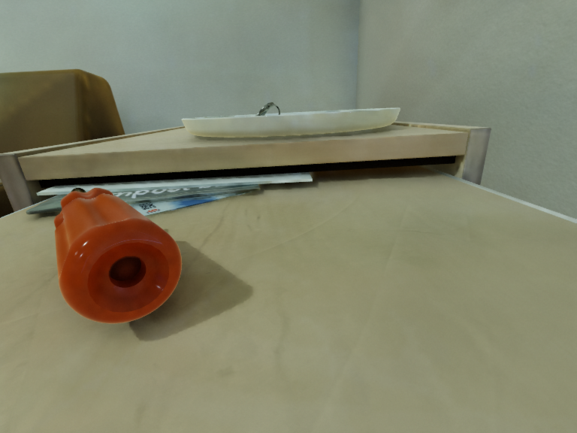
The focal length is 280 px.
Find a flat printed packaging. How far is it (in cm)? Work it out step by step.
Location: (293, 177)
Opposite edges: (40, 191), (311, 176)
Size in pixels = sqrt((311 - 40)^2 + (191 - 176)^2) = 271 px
True size ≈ 21.5 cm
Distance from the camera = focal length * true size / size in pixels = 280 * 21.5 / 271 = 22.2 cm
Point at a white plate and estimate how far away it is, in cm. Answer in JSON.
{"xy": [233, 127], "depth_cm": 25.3}
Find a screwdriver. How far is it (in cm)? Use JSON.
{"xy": [93, 280], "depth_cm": 6.8}
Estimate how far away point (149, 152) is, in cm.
21.9
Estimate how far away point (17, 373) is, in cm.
6.9
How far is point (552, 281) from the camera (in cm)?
9.5
